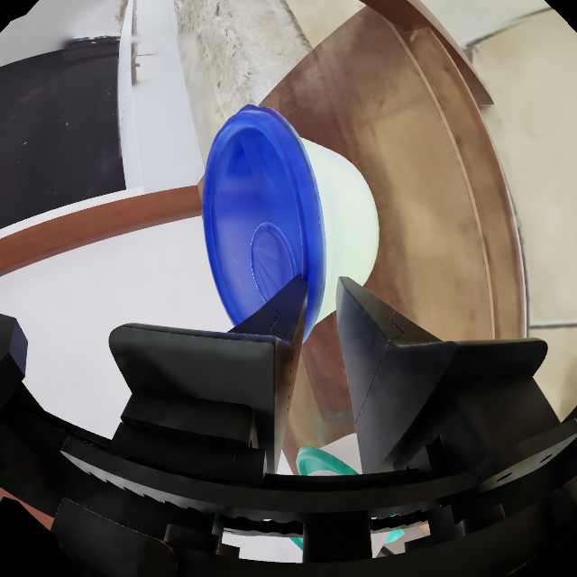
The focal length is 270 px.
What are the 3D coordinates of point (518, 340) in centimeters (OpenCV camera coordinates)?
(4.1, 0.9, 3.4)

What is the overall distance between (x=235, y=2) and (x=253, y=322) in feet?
1.854

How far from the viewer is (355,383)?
7.9 centimetres

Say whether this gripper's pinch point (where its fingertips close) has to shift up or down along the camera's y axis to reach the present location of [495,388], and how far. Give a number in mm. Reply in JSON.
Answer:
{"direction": "down", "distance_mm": 19}

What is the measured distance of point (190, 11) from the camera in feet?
1.051

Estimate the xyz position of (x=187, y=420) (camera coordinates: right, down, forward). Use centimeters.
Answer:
(-1.6, 2.2, 3.8)

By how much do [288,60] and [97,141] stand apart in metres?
0.645

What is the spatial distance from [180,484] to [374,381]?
5.3cm

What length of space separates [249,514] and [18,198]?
907 mm

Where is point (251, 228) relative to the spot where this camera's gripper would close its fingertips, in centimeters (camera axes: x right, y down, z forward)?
(-3.2, -3.2, 3.0)

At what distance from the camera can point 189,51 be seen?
37.1 cm

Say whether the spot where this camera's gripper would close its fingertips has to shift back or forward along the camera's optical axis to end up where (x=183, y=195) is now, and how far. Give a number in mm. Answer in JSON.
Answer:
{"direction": "forward", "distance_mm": 270}

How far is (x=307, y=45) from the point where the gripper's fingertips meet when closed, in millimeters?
487

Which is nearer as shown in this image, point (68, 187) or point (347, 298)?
point (347, 298)

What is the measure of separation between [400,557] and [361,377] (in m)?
0.063

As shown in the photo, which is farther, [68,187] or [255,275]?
[68,187]

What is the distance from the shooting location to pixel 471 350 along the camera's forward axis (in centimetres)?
3.4

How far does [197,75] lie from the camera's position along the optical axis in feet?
1.228

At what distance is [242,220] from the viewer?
14.8cm

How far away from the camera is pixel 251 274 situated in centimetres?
15.2

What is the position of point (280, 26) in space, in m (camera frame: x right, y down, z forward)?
(-0.014, -0.466, 0.309)

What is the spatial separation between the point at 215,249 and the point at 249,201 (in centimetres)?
7.7

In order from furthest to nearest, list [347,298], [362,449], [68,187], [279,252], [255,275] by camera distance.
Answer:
[68,187], [255,275], [279,252], [347,298], [362,449]

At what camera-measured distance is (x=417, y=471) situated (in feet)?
0.126

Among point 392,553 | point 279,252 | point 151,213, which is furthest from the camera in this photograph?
point 151,213

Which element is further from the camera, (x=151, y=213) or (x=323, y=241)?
(x=151, y=213)

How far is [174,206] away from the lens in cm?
37.1
